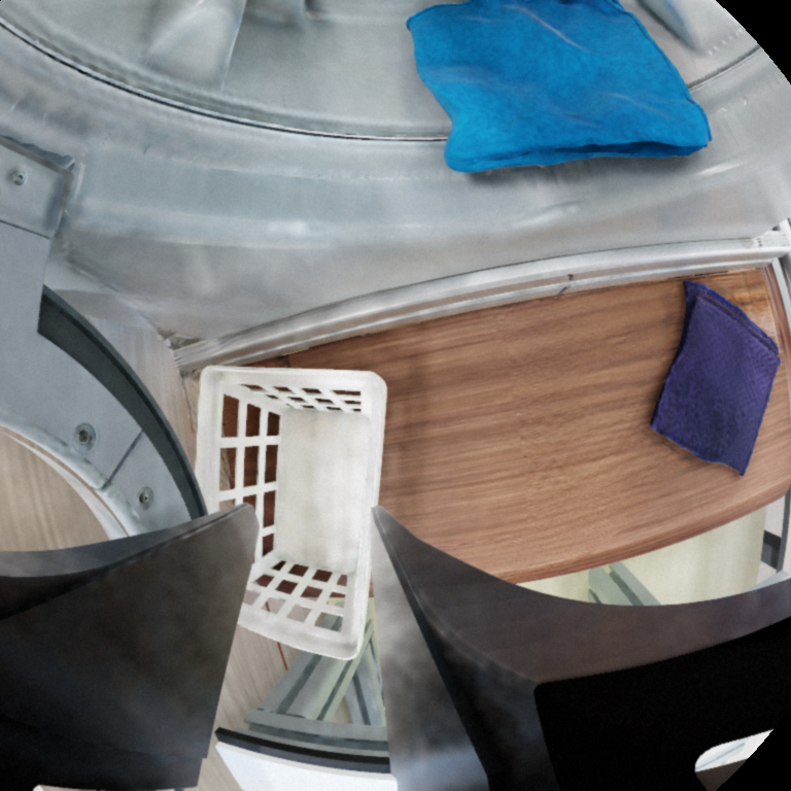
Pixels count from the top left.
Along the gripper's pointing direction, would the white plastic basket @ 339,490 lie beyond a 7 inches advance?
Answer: no
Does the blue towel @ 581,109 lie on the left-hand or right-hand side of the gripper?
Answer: right
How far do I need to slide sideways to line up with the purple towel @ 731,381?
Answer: right by 10.3 inches
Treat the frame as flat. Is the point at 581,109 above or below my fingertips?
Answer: above
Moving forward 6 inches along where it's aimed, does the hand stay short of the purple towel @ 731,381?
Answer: no
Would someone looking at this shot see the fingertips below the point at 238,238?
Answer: yes
